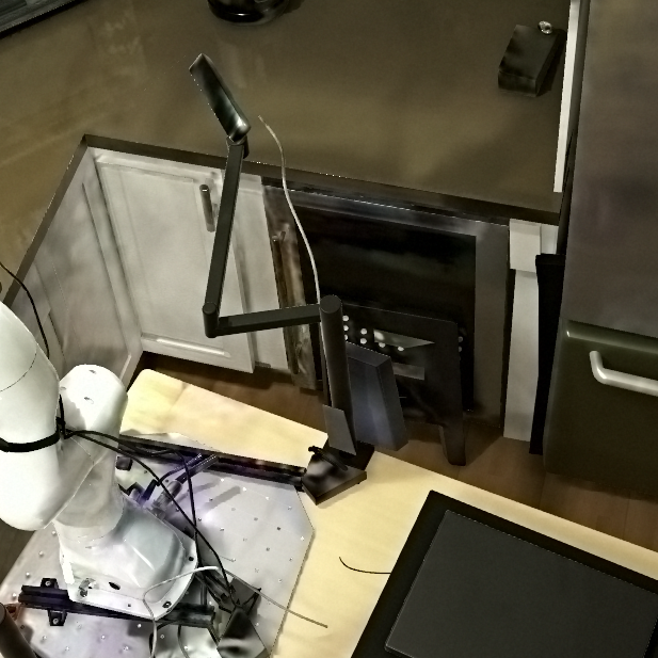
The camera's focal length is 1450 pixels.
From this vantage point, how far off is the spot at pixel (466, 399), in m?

3.31 m

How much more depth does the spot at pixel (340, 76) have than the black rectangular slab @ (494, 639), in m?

0.71 m

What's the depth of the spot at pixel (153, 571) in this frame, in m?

2.23 m

